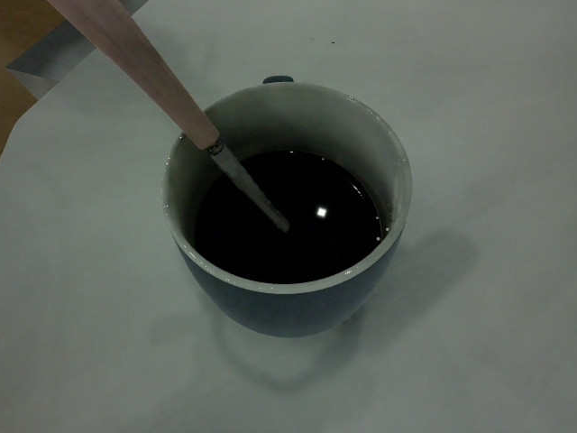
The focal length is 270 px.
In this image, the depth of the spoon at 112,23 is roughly 6.5 centimeters.
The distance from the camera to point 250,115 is 11.3 centimeters.
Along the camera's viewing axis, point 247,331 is 14.4 centimeters out.
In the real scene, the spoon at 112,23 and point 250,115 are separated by 5.5 centimeters, point to point.
